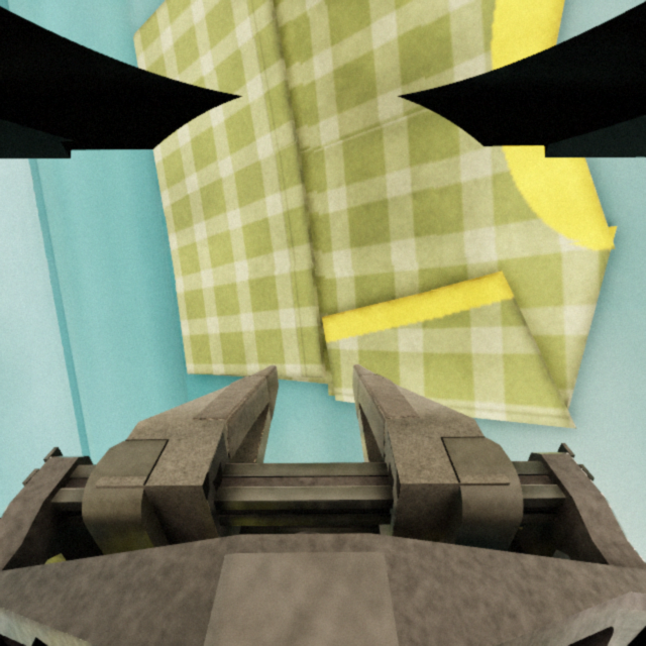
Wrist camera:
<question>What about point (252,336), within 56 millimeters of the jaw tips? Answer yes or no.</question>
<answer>no</answer>
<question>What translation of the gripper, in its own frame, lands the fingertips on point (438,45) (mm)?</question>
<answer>65 to the right, 149 up, 77 forward</answer>
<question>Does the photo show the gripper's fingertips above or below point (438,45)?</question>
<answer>below</answer>
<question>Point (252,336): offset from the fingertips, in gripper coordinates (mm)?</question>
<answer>50 to the left, 27 down, 79 forward</answer>
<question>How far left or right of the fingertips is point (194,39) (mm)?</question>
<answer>94 to the left</answer>
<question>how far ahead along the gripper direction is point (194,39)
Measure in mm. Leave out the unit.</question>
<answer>185</answer>
